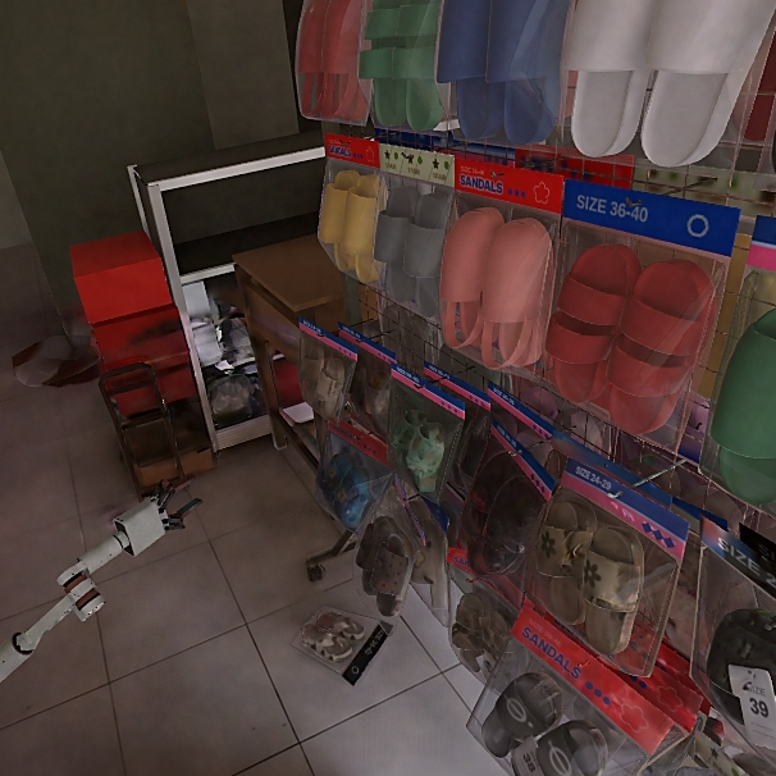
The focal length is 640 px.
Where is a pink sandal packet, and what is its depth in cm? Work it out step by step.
Pixel: (503, 219)
Opposite edges: (485, 365), (510, 166)
Size in the image = √((510 - 485)² + (365 - 166)²) = 201 px
Physical size ≈ 28.0 cm
Distance = focal length × physical size / size in the image = 640 × 28.0 / 201 = 89.2 cm
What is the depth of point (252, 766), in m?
1.511
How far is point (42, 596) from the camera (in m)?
2.085
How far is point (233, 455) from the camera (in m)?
2.627
